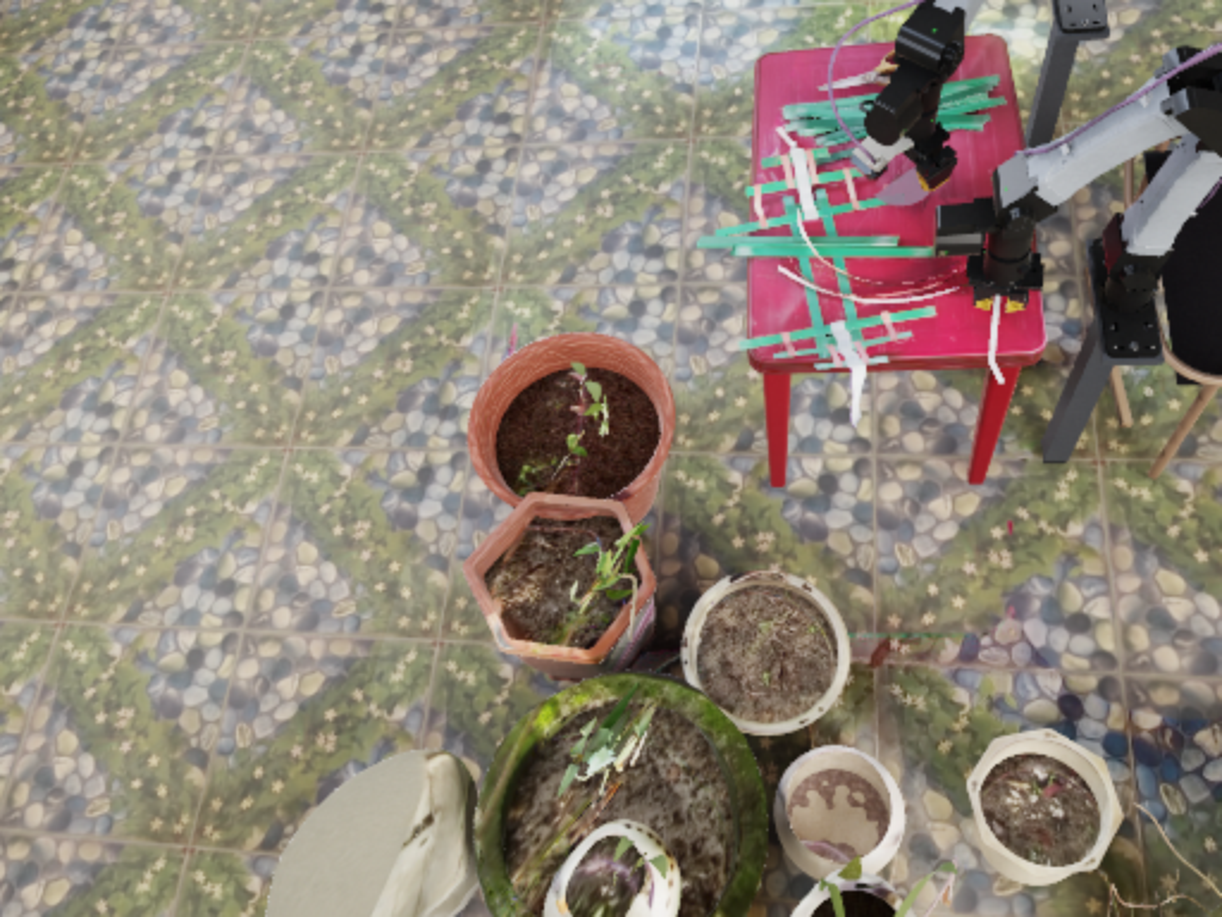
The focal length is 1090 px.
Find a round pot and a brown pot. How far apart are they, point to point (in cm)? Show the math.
Round pot: pixel (791, 672), depth ≈ 176.9 cm
Brown pot: pixel (562, 614), depth ≈ 175.8 cm
Offset in the image plane ≈ 38.5 cm
Depth offset = 176.9 − 175.8 = 1.1 cm
Straight-line distance = √(offset in the image plane² + depth offset²) = √(38.5² + 1.1²) = 38.5 cm
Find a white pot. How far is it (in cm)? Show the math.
Position in the image: (1034, 832)
Edges: (973, 827), (1112, 781)
Size in pixels = √((1112 − 973)² + (827 − 781)²) = 146 px
True size ≈ 21.4 cm
Depth = focal length × true size ÷ size in pixels = 1090 × 21.4 ÷ 146 = 159.8 cm
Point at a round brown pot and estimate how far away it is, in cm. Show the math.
Position in the image: (612, 392)
Edges: (470, 408), (672, 436)
Size in pixels = √((672 − 470)² + (436 − 408)²) = 204 px
True size ≈ 37.2 cm
Depth = focal length × true size ÷ size in pixels = 1090 × 37.2 ÷ 204 = 198.8 cm
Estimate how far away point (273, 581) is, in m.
2.156
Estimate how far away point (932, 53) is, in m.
1.435
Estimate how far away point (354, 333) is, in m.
2.395
